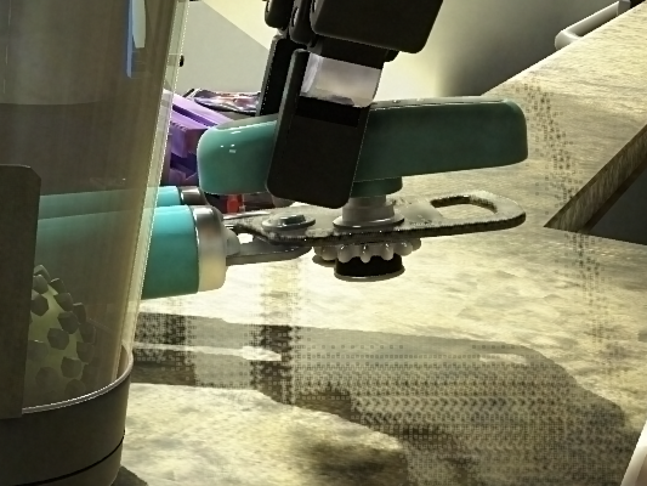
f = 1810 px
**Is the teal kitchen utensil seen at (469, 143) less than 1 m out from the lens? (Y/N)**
Y

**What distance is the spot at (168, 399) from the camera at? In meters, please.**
0.441 m

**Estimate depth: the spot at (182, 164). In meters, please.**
1.074 m

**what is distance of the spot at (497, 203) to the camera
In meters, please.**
0.498 m

